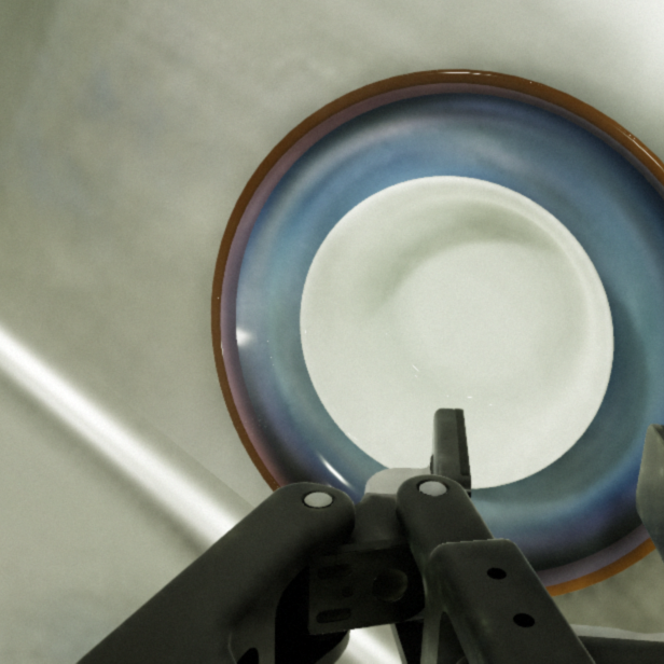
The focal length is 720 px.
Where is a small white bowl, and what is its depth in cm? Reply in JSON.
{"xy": [538, 364], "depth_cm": 29.9}
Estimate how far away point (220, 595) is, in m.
0.09
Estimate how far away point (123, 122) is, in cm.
34.2
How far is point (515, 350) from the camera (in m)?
0.30
